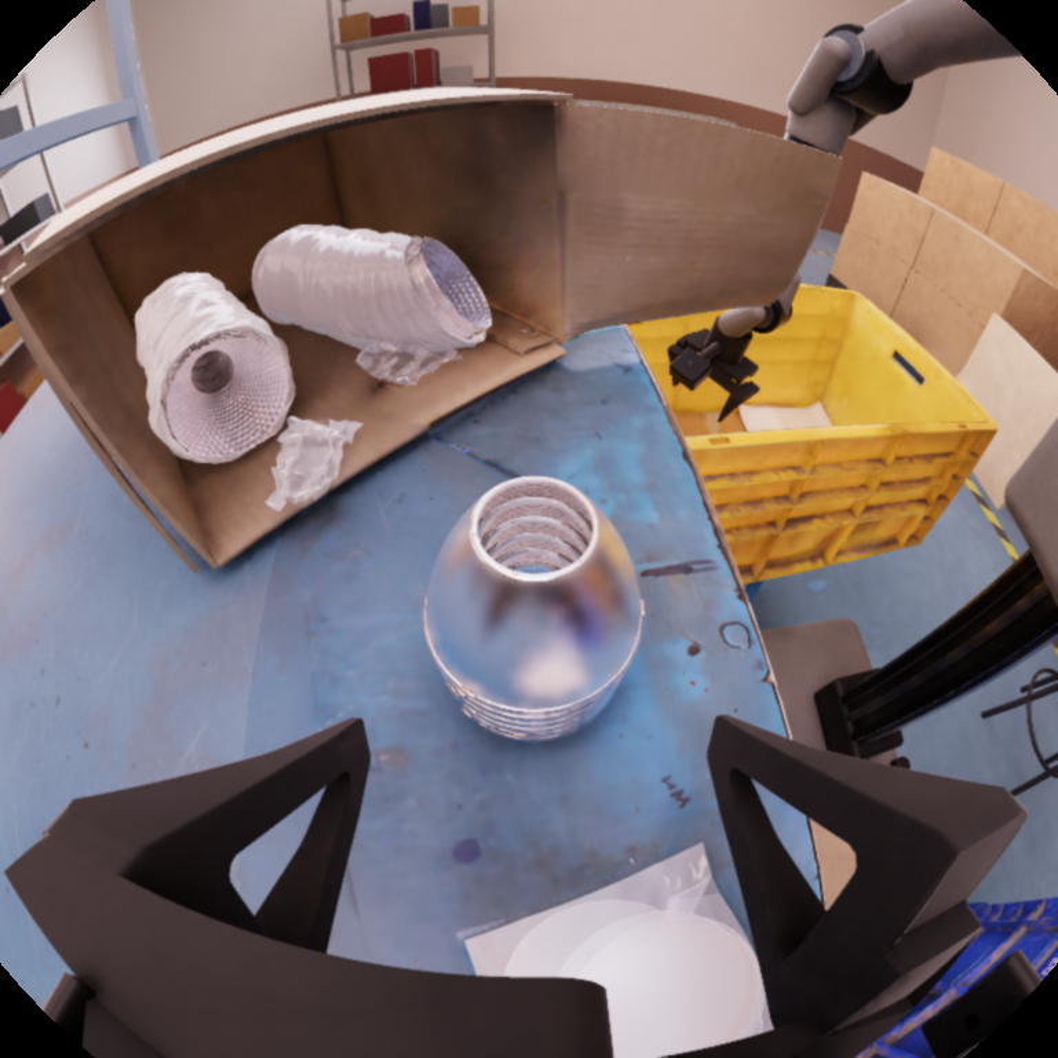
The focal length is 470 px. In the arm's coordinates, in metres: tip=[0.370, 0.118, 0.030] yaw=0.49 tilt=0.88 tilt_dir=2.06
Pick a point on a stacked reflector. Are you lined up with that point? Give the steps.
Stacked reflector: pixel (528, 642)
Where the gripper would land if lowered vertically: (536, 774)
Error right in the image: about -0.003 m
Error up in the image: about 0.023 m
Image right, in the arm's axes = (cos(yaw), sin(yaw)) = (cos(0.49), sin(0.49)) = (0.882, 0.471)
Image up, in the arm's axes = (-sin(yaw), cos(yaw)) = (-0.471, 0.882)
Move = error right * image right + error up * image up = -0.003 * (0.882, 0.471) + 0.023 * (-0.471, 0.882) = (-0.013, 0.019) m
Goal = tip + move = (0.370, 0.118) + (-0.013, 0.019) = (0.357, 0.137) m
Distance to move = sqrt((-0.013)^2 + 0.019^2) = 0.023 m
Lined up (within 0.02 m)? 0.023 >= 0.02, so no
